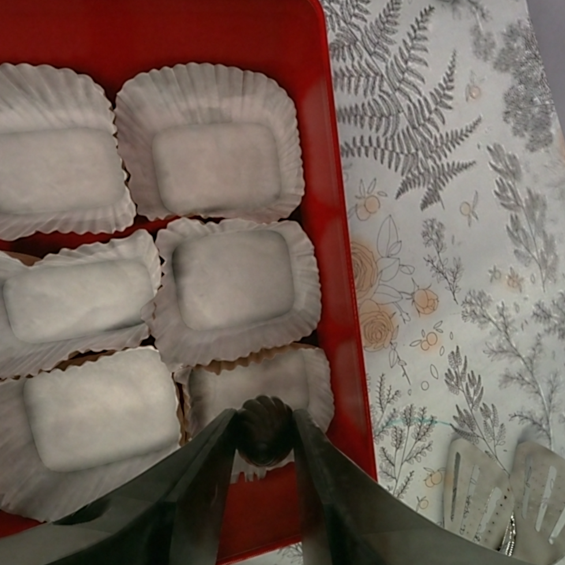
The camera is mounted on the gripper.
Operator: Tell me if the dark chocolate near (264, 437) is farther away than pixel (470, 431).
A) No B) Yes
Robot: A
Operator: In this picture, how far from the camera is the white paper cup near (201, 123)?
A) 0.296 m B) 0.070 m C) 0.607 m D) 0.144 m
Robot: D
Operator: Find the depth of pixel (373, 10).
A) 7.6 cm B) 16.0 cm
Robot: B
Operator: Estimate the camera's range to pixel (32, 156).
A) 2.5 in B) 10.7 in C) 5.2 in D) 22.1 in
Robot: C
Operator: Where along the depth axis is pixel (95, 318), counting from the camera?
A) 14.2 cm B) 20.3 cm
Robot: A
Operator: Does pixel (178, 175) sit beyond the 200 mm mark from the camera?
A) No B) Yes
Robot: A
